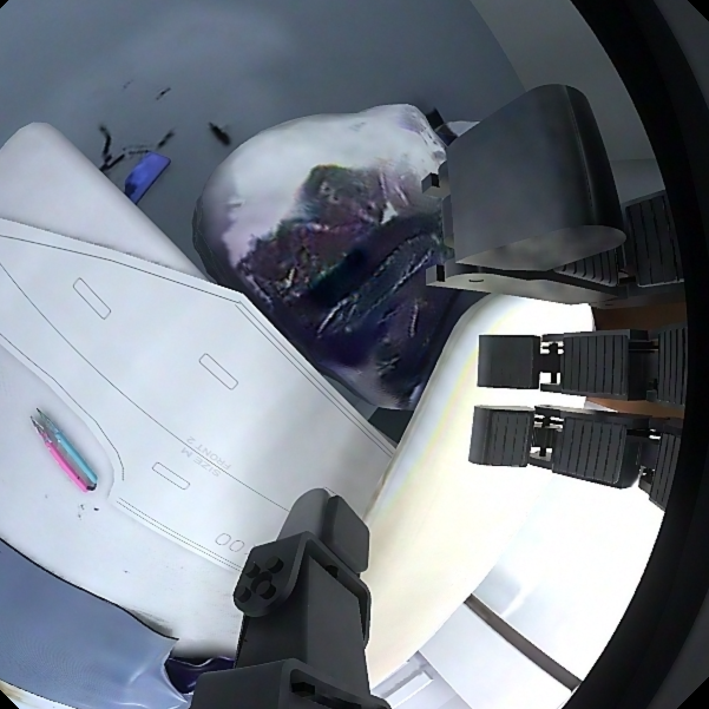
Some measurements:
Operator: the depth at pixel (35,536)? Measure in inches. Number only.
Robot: 8.3
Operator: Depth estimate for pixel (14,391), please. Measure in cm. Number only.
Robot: 19.0
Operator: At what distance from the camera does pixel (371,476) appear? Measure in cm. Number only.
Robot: 40.8
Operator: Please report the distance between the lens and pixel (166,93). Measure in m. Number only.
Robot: 0.694
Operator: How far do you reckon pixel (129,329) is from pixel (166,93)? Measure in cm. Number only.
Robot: 98.1
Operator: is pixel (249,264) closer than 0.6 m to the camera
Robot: Yes.
